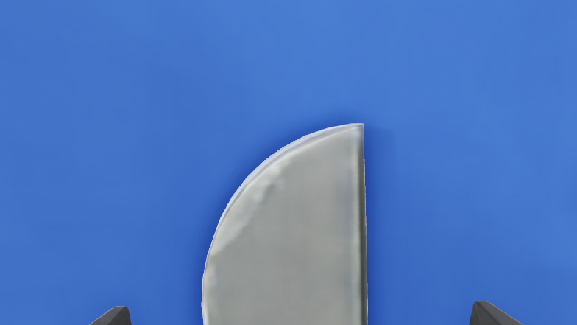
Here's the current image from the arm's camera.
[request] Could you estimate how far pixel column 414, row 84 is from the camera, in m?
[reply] 0.163 meters
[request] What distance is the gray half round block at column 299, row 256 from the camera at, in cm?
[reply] 14.2 centimeters
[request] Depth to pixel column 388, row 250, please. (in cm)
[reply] 16.5 centimeters
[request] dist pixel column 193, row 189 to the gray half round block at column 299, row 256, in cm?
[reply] 4.4 centimeters
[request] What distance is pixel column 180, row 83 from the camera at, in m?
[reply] 0.160 meters
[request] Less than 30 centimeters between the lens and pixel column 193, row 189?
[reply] yes
